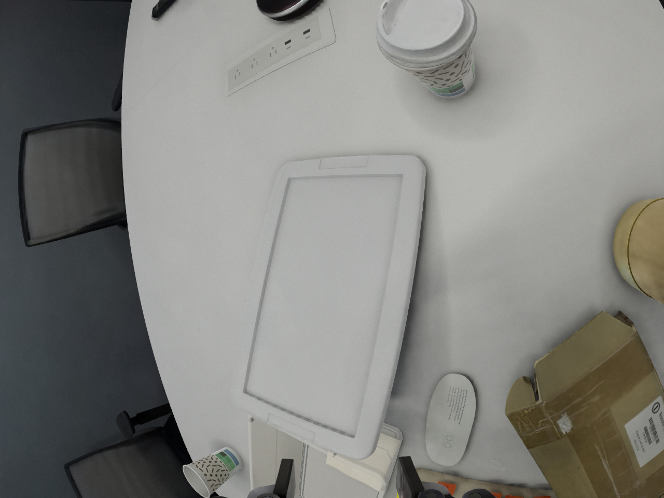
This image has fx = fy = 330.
For this image, determine the depth of the coffee cup @ x=457, y=78. In cm, please. Tell me briefly.
The range from the camera to the coffee cup @ x=457, y=78 is 26.4 centimetres.
For this image, determine the depth of the white bin lid @ x=336, y=374. In cm, please. Tell me briefly.
The range from the camera to the white bin lid @ x=336, y=374 is 32.8 centimetres.
For this image, determine the depth of the paper cup @ x=209, y=467. In cm, please. Tell me briefly.
The range from the camera to the paper cup @ x=209, y=467 is 53.1 centimetres.
For this image, determine the depth of pixel x=354, y=213. In cm, please. Tell me briefly.
The range from the camera to pixel x=354, y=213 is 36.6 centimetres.
